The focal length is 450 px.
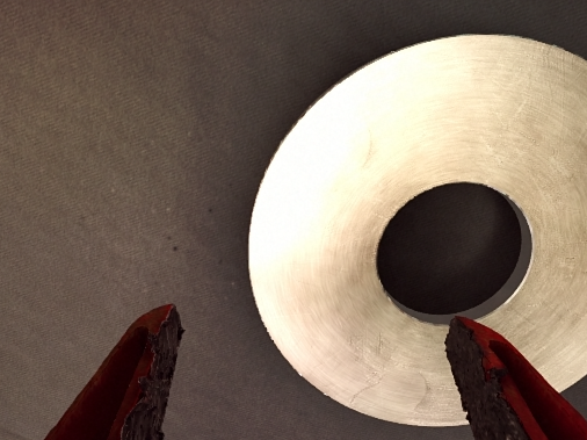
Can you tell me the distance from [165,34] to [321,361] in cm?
13.1

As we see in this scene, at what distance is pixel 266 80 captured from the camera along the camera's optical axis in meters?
0.169

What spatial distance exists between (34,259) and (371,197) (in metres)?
0.144

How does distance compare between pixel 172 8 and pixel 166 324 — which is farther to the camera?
pixel 172 8

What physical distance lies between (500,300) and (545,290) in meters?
0.014

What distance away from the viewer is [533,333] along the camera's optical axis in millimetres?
162

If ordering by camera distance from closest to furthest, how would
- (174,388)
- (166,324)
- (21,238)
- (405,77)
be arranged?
1. (166,324)
2. (405,77)
3. (21,238)
4. (174,388)

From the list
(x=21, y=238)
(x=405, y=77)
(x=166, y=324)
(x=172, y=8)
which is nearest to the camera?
(x=166, y=324)

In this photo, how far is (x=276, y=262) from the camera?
0.502ft

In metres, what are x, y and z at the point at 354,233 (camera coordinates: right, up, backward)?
(0.020, -0.005, -0.151)

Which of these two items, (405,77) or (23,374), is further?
(23,374)

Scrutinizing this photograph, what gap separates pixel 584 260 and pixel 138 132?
0.536 ft

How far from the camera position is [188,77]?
0.168 metres

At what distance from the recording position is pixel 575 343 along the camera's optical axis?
0.163m

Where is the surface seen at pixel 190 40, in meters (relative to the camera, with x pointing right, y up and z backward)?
(-0.037, 0.065, -0.164)

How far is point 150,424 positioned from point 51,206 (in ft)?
0.447

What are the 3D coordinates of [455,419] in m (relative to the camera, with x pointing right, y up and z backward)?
(0.060, -0.075, -0.172)

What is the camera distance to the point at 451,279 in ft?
0.634

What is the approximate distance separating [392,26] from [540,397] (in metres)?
0.130

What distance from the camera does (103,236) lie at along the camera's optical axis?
0.185 meters

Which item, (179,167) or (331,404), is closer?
(179,167)

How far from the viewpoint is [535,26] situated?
16.6cm

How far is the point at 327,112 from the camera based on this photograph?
139mm
